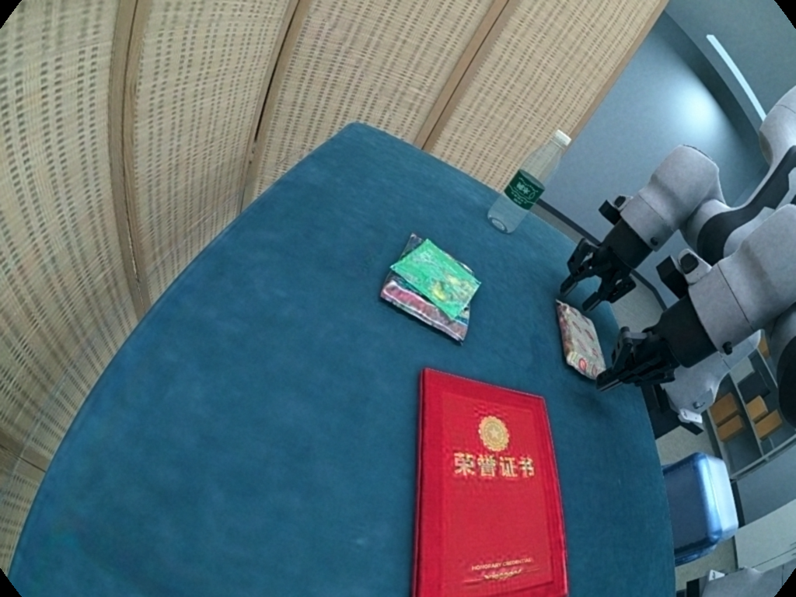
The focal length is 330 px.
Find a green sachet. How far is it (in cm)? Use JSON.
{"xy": [461, 286], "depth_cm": 39.0}
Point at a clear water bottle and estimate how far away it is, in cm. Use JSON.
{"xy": [526, 188], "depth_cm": 54.1}
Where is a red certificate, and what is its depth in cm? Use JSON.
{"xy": [482, 464], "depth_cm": 25.1}
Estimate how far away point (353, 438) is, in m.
0.23
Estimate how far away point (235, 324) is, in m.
0.25
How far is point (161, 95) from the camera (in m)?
0.41
